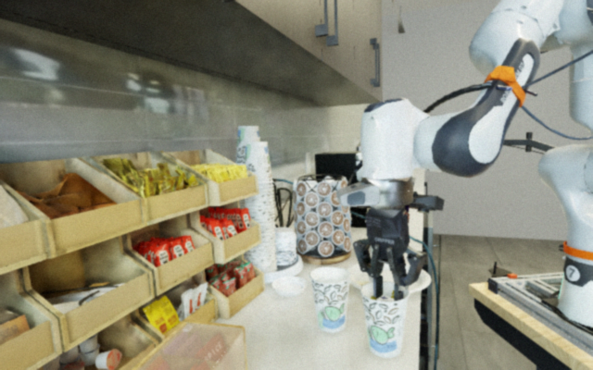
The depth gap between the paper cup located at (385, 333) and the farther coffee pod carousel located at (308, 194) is 18.3 inches.
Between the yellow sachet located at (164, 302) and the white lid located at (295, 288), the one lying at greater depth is the white lid.
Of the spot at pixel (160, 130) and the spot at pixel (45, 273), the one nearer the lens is the spot at pixel (45, 273).
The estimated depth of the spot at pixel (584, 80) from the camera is 27.2 inches.
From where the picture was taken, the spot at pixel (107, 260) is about 24.4 inches away.
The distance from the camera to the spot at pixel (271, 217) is 37.5 inches.
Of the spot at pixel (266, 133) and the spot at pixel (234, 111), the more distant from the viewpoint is the spot at pixel (266, 133).
